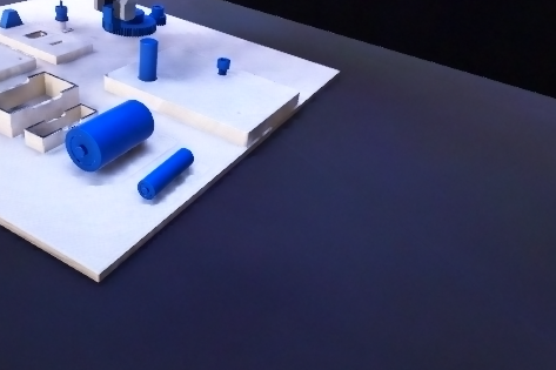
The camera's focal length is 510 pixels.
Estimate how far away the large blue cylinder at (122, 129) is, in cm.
35.6
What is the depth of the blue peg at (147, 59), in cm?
44.2
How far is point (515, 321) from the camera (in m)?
0.299
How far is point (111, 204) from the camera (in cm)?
32.8
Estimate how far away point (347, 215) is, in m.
0.364
